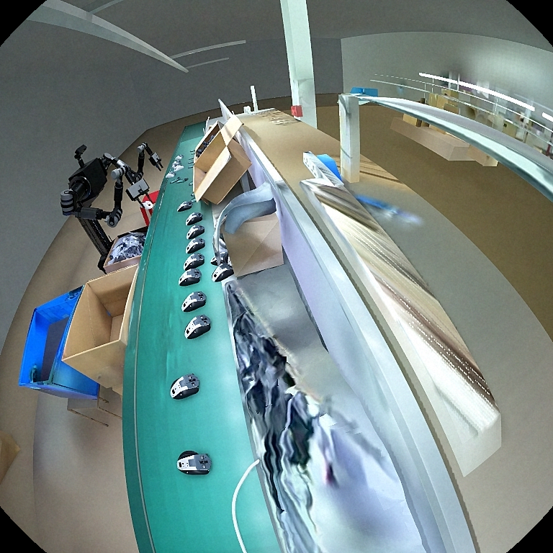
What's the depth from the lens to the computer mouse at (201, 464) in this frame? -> 54.9 cm.
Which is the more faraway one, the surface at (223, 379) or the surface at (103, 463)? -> The surface at (103, 463).
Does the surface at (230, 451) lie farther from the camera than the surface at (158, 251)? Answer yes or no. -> No.
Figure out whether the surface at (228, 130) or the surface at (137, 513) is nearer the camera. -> The surface at (137, 513).
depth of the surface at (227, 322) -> 91.7 cm.
